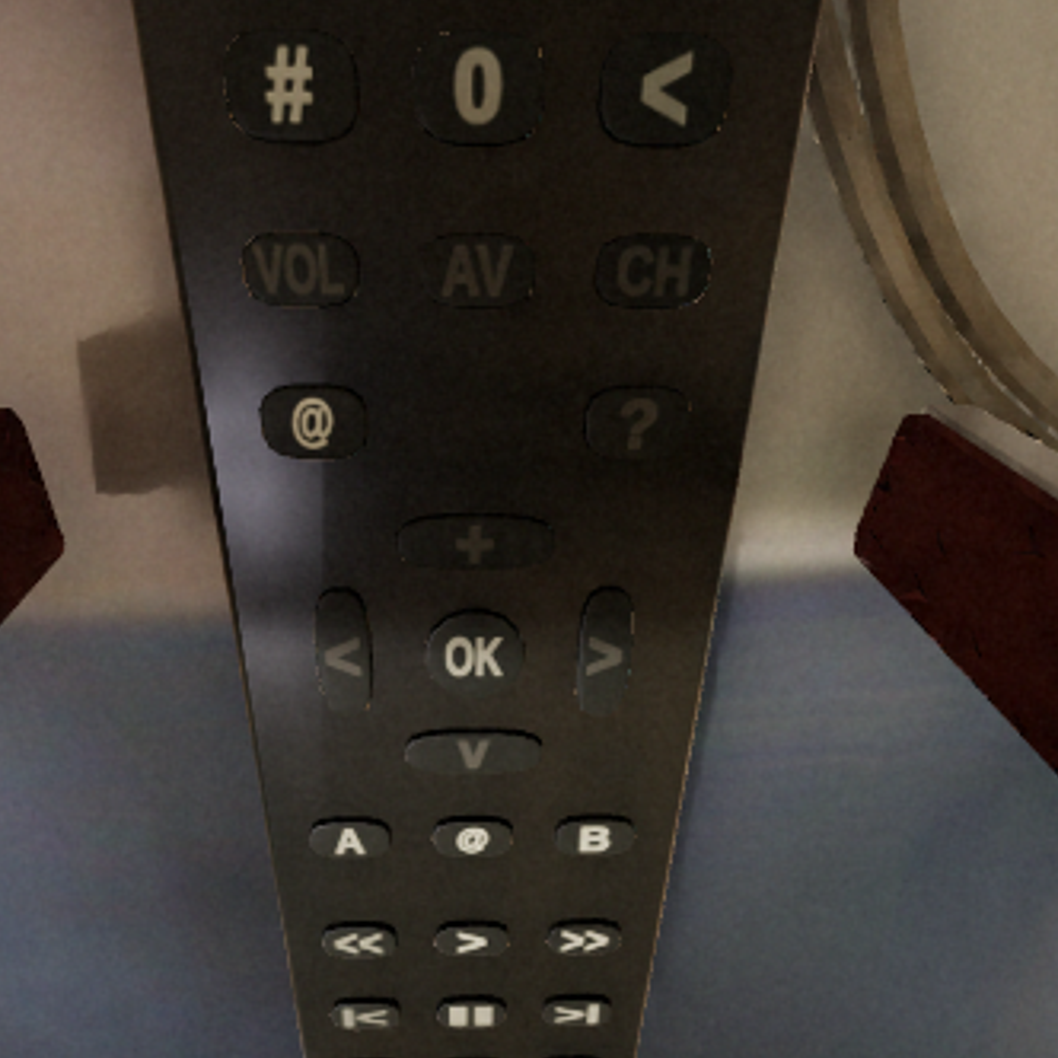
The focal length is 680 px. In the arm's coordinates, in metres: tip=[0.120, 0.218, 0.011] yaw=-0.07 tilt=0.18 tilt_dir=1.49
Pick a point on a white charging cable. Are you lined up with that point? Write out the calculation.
White charging cable: pixel (925, 256)
Where the gripper would land: (463, 451)
Offset right in the picture ≈ 0.050 m
Offset up in the picture ≈ 0.023 m
Picture right, in the arm's axes = (cos(yaw), sin(yaw)) = (cos(-0.07), sin(-0.07)) = (0.998, -0.070)
Picture up, in the arm's axes = (-sin(yaw), cos(yaw)) = (0.070, 0.998)
Move = offset right × picture right + offset up × picture up = 0.050 × (0.998, -0.070) + 0.023 × (0.070, 0.998) = (0.052, 0.019) m
Goal = tip + move = (0.120, 0.218) + (0.052, 0.019) = (0.172, 0.237) m
Distance to move = √(0.052² + 0.019²) = 0.055 m
Lined up (within 0.02 m)? 0.055 ≥ 0.02, so no
